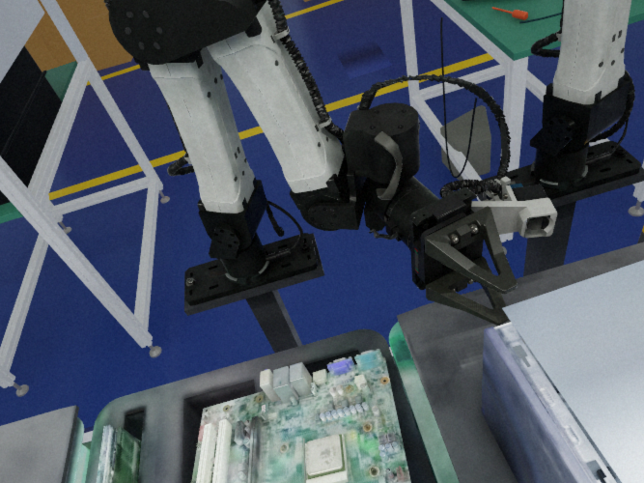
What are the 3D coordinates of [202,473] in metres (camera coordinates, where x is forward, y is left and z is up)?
(0.520, 0.132, -0.255)

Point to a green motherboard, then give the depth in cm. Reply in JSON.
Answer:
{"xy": [324, 454], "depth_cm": 49.3}

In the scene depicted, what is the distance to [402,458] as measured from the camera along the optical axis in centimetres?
47.2

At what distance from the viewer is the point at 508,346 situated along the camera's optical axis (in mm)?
398

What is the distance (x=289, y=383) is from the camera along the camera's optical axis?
0.558 m

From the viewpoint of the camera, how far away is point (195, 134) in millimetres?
517

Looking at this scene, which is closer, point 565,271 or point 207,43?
point 207,43

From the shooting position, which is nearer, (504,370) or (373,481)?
(504,370)

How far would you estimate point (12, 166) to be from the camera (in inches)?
51.35

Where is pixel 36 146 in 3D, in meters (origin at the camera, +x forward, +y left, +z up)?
(1.458, 0.876, 0.289)

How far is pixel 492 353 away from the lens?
407mm

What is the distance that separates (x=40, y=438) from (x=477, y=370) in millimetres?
560

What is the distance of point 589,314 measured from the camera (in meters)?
0.400

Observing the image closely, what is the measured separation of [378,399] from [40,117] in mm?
1505

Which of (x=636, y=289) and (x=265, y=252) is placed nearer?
(x=636, y=289)

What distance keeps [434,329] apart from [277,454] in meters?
0.238

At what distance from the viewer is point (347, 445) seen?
1.649 ft

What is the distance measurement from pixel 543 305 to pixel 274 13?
0.333 metres
